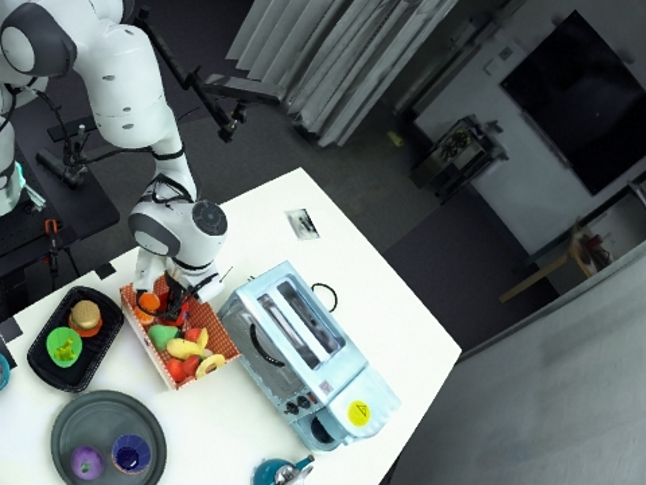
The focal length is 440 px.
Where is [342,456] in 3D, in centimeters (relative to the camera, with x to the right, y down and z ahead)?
(5.4, 56.1, 105.7)

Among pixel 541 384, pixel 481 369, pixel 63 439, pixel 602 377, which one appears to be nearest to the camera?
pixel 63 439

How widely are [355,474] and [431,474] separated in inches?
33.61

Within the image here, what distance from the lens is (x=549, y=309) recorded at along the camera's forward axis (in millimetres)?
2110

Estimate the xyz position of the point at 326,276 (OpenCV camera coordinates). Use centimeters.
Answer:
(1.1, 10.9, 139.0)

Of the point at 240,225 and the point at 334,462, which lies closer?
the point at 334,462

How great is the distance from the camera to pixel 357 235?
158.7 cm

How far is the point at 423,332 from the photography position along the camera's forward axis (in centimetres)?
148.6

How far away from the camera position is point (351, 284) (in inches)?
56.31

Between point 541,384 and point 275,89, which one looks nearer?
point 275,89

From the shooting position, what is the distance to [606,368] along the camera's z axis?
4.203ft

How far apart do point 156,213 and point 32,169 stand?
0.61 metres

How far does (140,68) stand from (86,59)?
2.94 inches

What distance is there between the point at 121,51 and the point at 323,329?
2.541 feet

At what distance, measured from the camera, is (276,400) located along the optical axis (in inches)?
39.28

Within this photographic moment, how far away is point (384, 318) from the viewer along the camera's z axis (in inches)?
55.98

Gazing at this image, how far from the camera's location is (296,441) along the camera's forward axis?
1018mm
